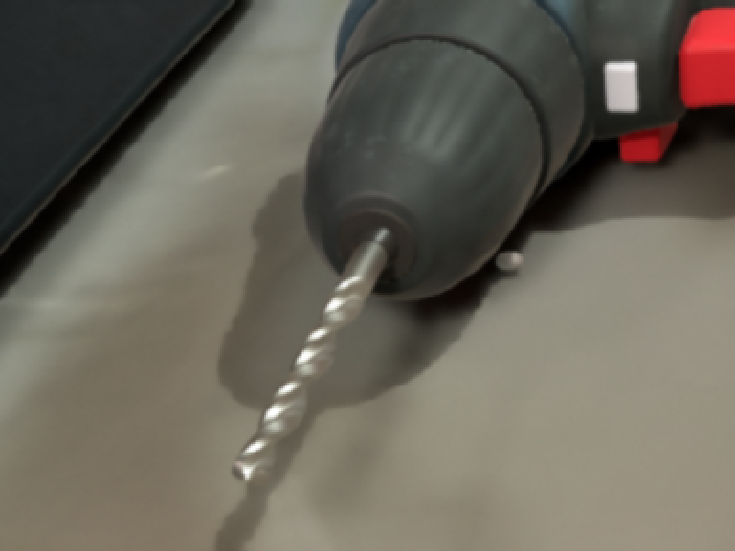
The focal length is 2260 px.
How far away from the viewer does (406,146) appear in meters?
0.375

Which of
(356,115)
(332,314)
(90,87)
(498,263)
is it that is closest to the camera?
(332,314)

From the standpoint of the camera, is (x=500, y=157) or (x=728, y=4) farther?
(x=728, y=4)

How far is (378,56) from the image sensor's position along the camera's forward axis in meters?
0.400

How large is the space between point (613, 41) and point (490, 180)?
0.054 metres

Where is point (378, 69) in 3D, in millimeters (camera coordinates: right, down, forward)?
(2, -36, 395)

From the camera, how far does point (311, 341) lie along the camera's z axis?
34.5cm

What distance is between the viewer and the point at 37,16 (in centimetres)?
48.9

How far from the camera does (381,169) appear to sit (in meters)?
0.374

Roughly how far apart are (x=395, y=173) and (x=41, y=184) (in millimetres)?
91

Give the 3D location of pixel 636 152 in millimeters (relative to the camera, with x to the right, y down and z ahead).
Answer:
(52, -24, 441)

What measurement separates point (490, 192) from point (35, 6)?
15.2cm

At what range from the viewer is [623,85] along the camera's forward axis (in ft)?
1.382

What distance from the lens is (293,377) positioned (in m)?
0.335

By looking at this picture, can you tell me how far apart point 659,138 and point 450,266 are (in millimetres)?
77

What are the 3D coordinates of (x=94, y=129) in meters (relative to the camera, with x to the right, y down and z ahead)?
(-0.055, -0.030, 0.457)

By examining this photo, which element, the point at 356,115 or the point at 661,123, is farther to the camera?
the point at 661,123

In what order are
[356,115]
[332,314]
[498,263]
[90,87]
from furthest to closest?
[90,87] > [498,263] > [356,115] > [332,314]

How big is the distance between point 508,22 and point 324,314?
0.264ft

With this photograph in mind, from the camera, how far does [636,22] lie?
0.422 meters

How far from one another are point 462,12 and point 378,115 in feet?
0.118

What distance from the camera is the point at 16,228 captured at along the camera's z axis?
42.1 cm
